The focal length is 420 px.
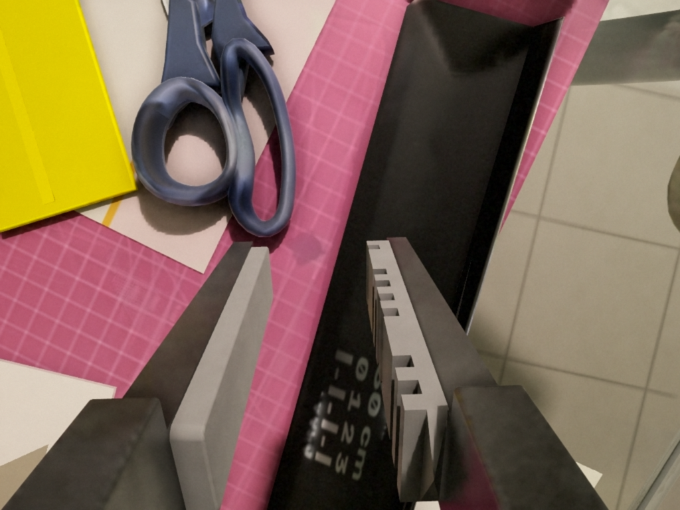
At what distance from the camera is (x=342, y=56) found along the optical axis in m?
0.176

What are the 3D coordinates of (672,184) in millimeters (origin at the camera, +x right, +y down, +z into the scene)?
(137, -29, 175)

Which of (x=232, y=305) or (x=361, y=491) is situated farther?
(x=361, y=491)

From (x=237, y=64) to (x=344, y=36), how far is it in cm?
4.6

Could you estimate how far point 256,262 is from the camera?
7.0 cm

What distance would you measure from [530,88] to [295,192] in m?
0.101

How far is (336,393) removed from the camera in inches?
6.94

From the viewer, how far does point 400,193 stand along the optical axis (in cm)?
17.5

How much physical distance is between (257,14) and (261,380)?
152mm

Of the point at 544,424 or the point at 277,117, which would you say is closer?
the point at 544,424

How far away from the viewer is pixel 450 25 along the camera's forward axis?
0.173 meters

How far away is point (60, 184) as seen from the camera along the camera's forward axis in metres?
0.173

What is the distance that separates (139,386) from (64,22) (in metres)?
0.192

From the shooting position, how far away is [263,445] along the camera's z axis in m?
0.179

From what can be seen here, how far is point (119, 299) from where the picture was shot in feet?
0.586

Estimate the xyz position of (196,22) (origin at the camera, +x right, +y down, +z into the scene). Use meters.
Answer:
(-0.056, -0.091, 0.165)

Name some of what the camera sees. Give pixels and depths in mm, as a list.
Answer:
- blue handled scissors (182, 74): 165 mm

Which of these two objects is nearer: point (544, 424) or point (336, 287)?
point (544, 424)
